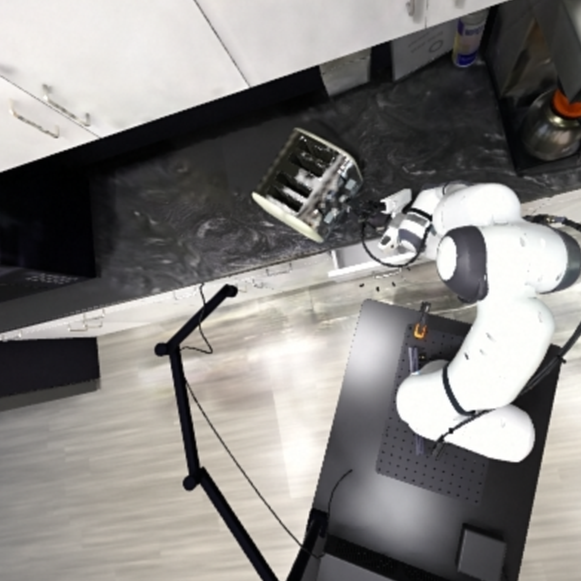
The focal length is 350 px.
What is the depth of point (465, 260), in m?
0.497
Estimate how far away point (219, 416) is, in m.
2.050
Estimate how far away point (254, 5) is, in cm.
61.3
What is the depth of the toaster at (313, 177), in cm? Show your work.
Actual span ≈ 27.4 cm
Edges: (285, 222), (334, 145)
Span in the image = sqrt((334 - 285)^2 + (222 - 145)^2) = 91 px
Distance = focal length * actual span / span in the image = 350 * 27.4 / 91 = 105.4 cm
